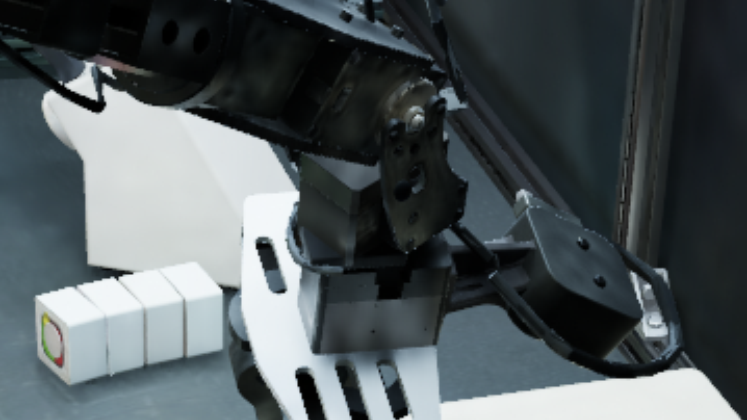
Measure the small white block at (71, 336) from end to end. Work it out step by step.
True size ≈ 5.2 cm
Edge pixels: (69, 287), (73, 384)
Apparent size = √((73 - 69)² + (384 - 287)²) = 97 px
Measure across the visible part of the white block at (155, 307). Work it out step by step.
True size ≈ 4.8 cm
Edge pixels: (145, 272), (172, 359)
Apparent size = √((172 - 145)² + (359 - 272)²) = 91 px
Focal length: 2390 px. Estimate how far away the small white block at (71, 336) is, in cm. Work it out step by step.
Distance from the camera = focal length × true size / apparent size = 2390 × 5.2 / 97 = 128.1 cm
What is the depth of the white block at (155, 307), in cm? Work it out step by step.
Distance from the camera = focal length × true size / apparent size = 2390 × 4.8 / 91 = 126.1 cm
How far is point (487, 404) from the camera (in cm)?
102.5
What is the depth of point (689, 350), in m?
1.277
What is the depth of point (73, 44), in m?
0.634
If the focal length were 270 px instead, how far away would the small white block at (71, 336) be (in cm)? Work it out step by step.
Distance from the camera = focal length × true size / apparent size = 270 × 5.2 / 97 = 14.5 cm
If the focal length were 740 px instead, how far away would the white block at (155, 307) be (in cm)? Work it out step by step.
Distance from the camera = focal length × true size / apparent size = 740 × 4.8 / 91 = 39.0 cm
